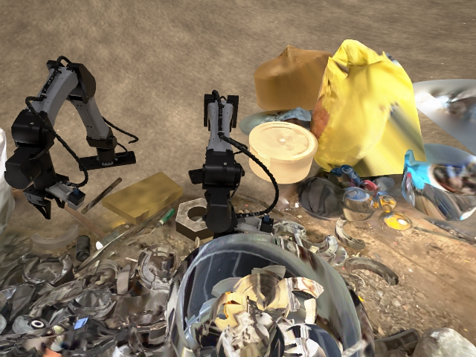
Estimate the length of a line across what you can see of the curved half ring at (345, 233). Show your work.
Actual size ≈ 11.1 cm
Opposite edges: (336, 222), (358, 249)
Size in the image = √((358 − 336)² + (249 − 222)²) = 35 px
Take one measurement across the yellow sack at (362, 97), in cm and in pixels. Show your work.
Actual size ≈ 49.3 cm
Opposite edges: (356, 40), (372, 176)
Size in the image = √((372 − 356)² + (176 − 40)²) = 137 px
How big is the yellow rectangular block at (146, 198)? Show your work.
Actual size ≈ 22.3 cm
Opposite edges: (116, 213), (178, 184)
Size in the image = √((178 − 116)² + (213 − 184)²) = 68 px
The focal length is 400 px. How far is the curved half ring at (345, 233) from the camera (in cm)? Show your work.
Depth = focal length × actual size / size in the image = 400 × 11.1 / 35 = 126.9 cm
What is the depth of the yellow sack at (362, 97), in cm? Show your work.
Depth = focal length × actual size / size in the image = 400 × 49.3 / 137 = 143.9 cm
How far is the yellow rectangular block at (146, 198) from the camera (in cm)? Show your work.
Depth = focal length × actual size / size in the image = 400 × 22.3 / 68 = 131.2 cm
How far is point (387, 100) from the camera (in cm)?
131.4
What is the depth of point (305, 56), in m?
1.518
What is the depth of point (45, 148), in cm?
95.0
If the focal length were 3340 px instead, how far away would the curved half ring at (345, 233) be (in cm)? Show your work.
Depth = focal length × actual size / size in the image = 3340 × 11.1 / 35 = 1059.3 cm
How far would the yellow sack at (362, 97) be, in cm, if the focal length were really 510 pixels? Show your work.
Depth = focal length × actual size / size in the image = 510 × 49.3 / 137 = 183.5 cm
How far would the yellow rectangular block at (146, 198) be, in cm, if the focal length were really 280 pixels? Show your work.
Depth = focal length × actual size / size in the image = 280 × 22.3 / 68 = 91.8 cm
